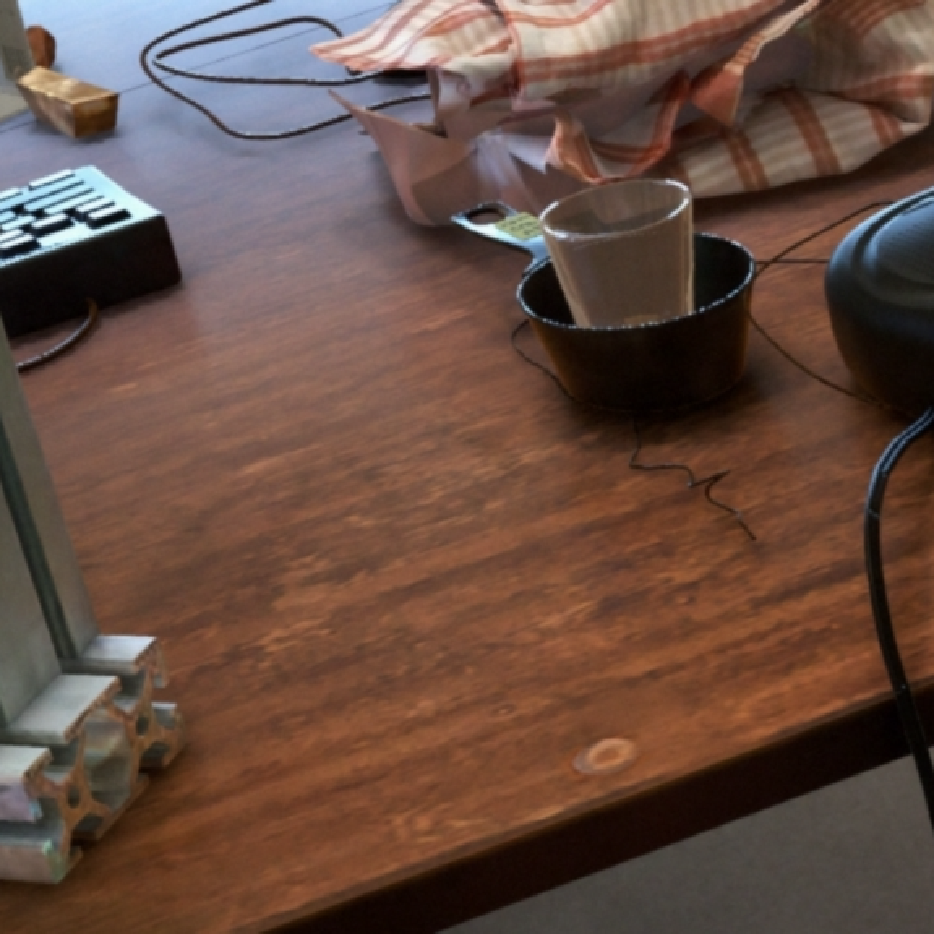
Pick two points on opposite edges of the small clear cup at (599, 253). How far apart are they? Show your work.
Real size ≈ 4.9 cm
Edge pixels: (549, 255), (692, 252)
Apparent size = √((692 − 549)² + (255 − 252)²) = 143 px
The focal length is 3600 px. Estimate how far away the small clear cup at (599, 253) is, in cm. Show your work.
Distance = focal length × real size / apparent size = 3600 × 4.9 / 143 = 123.4 cm
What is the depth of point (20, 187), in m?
1.612
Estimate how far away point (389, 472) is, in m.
1.247
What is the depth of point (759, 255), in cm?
134.5
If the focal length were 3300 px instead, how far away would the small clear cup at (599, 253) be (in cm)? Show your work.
Distance = focal length × real size / apparent size = 3300 × 4.9 / 143 = 113.1 cm
